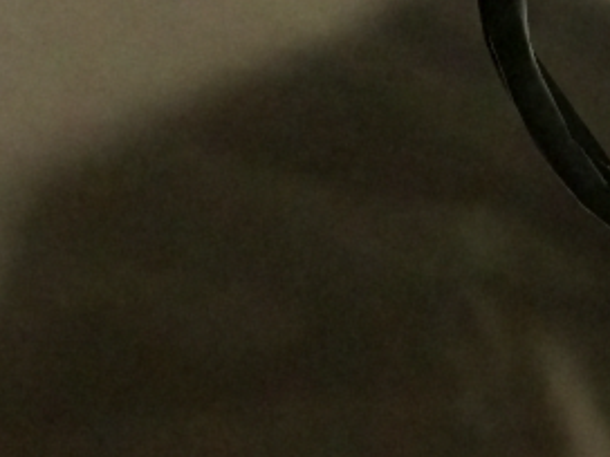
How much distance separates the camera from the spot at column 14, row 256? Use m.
0.336
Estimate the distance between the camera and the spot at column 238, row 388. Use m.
0.337
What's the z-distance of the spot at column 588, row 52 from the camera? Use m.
0.480
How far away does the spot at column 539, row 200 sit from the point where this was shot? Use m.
0.422
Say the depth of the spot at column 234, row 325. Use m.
0.348
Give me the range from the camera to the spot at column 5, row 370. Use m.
0.316
